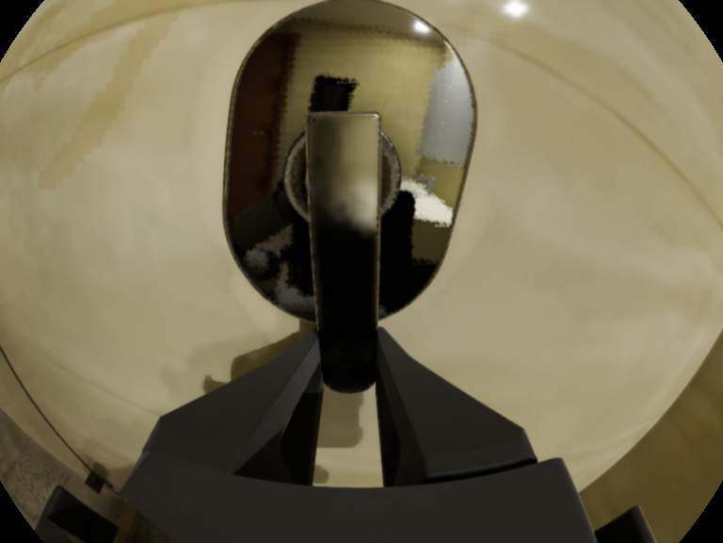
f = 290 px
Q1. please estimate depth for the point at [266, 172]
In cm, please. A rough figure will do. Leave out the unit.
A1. 11

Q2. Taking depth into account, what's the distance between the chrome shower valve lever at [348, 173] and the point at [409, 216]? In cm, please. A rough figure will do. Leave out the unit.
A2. 5

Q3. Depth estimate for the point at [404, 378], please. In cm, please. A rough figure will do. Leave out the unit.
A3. 6

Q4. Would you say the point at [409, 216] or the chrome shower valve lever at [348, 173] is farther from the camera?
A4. point at [409, 216]

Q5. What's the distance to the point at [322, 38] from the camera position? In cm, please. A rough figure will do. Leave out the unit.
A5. 8

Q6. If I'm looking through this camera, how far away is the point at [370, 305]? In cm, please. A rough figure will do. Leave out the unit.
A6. 9

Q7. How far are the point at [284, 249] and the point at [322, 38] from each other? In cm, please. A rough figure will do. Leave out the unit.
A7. 9

